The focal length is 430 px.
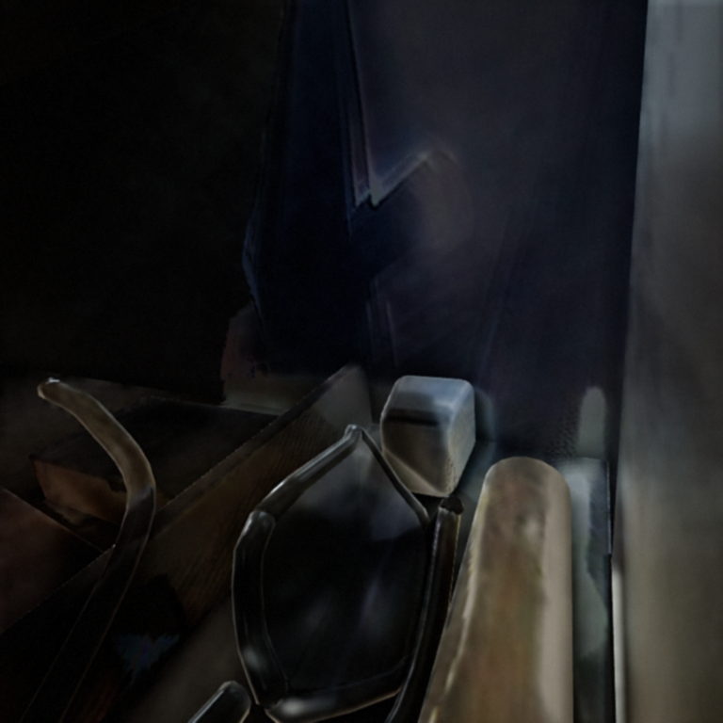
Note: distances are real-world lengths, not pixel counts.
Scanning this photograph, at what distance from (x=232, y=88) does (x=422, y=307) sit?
0.078m

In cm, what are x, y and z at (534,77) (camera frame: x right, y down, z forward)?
(3.4, -5.6, 8.5)

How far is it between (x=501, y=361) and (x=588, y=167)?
0.148 ft

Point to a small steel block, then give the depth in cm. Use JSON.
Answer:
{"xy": [413, 441], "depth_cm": 9.0}

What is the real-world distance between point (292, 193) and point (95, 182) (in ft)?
0.279

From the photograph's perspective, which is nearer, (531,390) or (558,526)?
(558,526)

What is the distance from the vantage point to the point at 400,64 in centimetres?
9.5

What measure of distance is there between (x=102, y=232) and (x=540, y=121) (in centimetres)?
15.2

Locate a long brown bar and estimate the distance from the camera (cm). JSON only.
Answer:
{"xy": [522, 538], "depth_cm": 6.2}

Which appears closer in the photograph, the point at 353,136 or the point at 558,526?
the point at 558,526

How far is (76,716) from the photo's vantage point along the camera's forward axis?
0.054 m

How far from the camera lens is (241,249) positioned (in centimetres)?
13.2

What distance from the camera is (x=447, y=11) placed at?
0.288 ft

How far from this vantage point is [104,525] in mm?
99

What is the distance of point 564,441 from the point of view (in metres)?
0.105

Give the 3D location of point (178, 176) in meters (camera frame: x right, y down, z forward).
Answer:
(-0.057, -0.058, 0.134)

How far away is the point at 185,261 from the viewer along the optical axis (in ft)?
0.475

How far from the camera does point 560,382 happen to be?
0.331ft

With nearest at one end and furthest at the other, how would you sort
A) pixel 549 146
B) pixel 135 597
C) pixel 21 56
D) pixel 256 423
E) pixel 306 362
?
pixel 135 597 < pixel 549 146 < pixel 256 423 < pixel 306 362 < pixel 21 56
